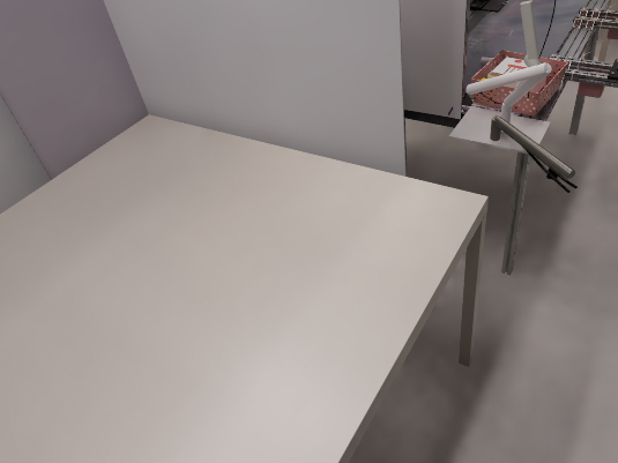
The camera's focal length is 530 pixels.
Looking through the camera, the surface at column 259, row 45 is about 5.0 ft away.
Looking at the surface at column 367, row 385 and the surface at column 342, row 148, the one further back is the surface at column 342, row 148.
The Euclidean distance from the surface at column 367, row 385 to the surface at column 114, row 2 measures 4.7 ft.
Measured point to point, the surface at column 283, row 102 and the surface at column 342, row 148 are 0.7 ft apart.
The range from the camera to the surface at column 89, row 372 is 3.9 ft.
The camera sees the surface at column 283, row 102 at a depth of 5.3 ft.
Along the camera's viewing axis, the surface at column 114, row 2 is 5.7 ft out.
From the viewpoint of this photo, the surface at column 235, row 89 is 5.6 ft away.
